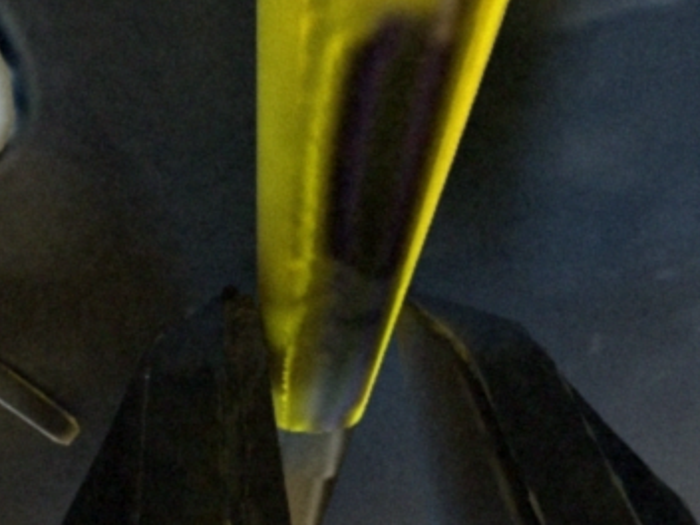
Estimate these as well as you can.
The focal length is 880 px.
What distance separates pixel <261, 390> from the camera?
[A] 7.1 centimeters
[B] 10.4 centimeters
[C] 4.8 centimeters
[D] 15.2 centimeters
[A]
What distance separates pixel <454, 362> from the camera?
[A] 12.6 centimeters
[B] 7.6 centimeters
[B]
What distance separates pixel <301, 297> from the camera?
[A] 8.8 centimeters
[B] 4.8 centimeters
[A]
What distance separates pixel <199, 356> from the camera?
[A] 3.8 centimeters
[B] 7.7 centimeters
[B]
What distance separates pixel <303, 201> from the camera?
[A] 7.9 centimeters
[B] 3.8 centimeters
[A]
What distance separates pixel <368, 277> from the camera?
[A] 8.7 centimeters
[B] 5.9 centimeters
[A]
